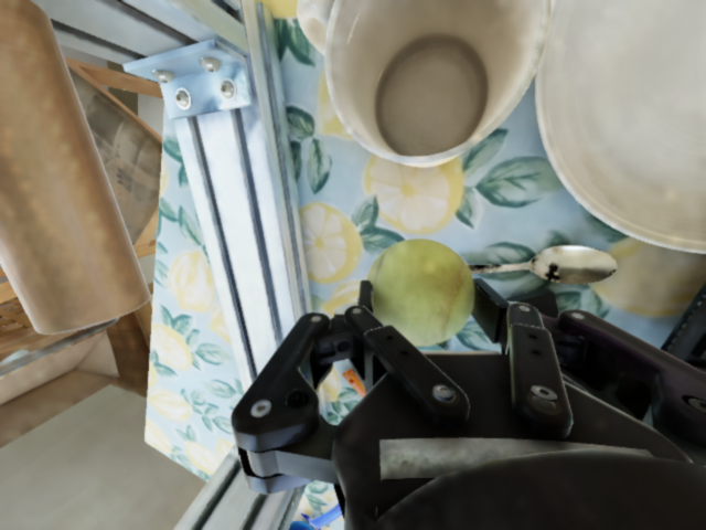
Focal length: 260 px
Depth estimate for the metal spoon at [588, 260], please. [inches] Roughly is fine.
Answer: About 7 in
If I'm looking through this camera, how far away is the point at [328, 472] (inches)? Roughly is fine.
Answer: About 3 in
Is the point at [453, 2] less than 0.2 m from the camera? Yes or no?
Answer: Yes
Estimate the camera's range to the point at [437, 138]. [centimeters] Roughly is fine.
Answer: About 19 cm
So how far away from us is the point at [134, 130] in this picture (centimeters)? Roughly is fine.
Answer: About 64 cm
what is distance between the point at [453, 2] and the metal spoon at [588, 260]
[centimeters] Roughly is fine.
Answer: About 18 cm
